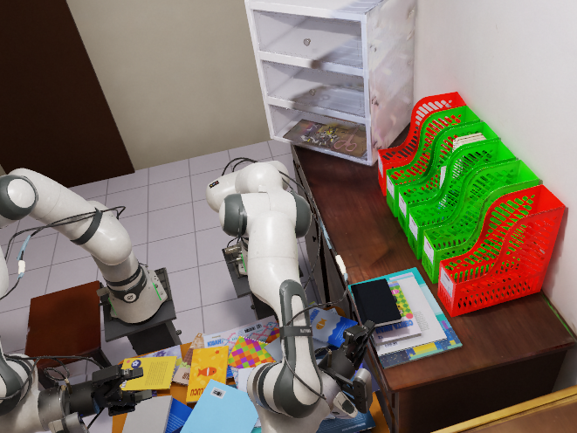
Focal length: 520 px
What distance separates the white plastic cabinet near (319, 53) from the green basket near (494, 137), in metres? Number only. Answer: 0.60
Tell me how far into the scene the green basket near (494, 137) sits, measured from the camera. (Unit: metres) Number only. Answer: 1.39
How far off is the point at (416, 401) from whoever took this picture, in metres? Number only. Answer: 1.28
